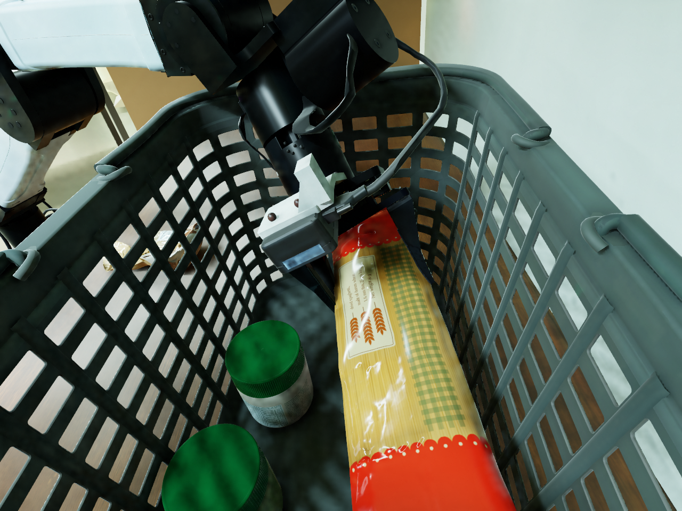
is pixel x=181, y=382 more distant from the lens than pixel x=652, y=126 yep
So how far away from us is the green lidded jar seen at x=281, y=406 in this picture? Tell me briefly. Looking through the camera, the green lidded jar seen at x=281, y=406 is about 0.331 metres away.
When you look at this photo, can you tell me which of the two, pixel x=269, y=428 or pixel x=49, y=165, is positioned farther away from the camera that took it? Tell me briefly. Ranking pixel x=269, y=428 and pixel x=49, y=165 by depth, the farther comes out as pixel x=49, y=165.
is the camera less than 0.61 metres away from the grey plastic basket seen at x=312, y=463 yep
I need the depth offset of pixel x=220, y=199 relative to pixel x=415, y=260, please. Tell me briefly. The camera's distance to pixel x=220, y=199 is greater than its distance to pixel x=415, y=260 by 0.102 metres.
